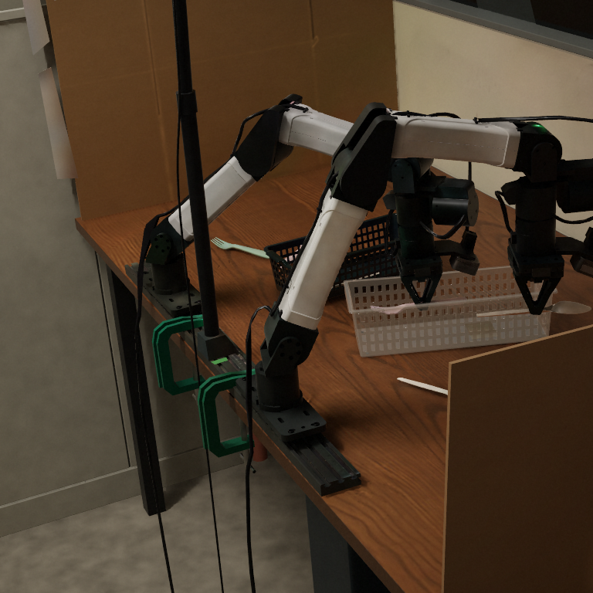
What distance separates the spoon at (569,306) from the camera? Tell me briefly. The depth of the spoon at (569,306) is 6.1 feet.
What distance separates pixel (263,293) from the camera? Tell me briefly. The depth of pixel (263,293) is 7.7 feet.
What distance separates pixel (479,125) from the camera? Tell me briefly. The depth of pixel (479,125) is 5.7 feet.
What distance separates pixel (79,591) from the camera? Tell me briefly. The depth of pixel (79,591) is 9.1 feet.
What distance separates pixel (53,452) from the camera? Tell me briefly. The depth of pixel (53,452) is 9.8 feet.
